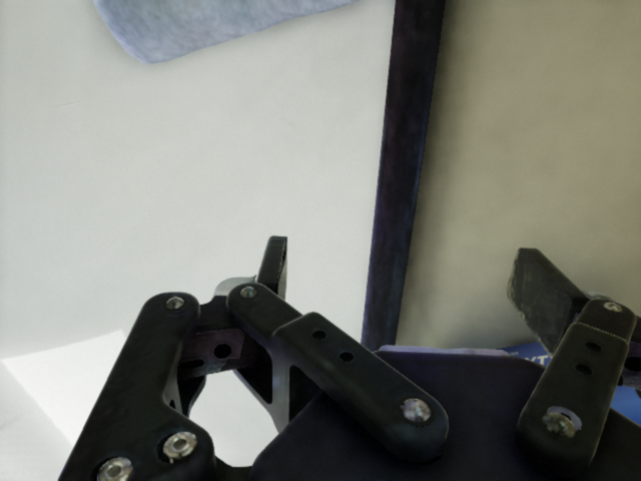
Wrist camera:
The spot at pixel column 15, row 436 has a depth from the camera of 358 millimetres.
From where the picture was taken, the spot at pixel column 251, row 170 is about 211 millimetres away.
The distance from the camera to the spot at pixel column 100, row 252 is 253 millimetres.
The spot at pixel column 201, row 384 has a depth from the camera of 115 millimetres.
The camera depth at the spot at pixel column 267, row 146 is 204 millimetres.
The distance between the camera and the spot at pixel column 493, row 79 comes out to 185 millimetres.
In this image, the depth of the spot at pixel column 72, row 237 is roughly 253 millimetres.
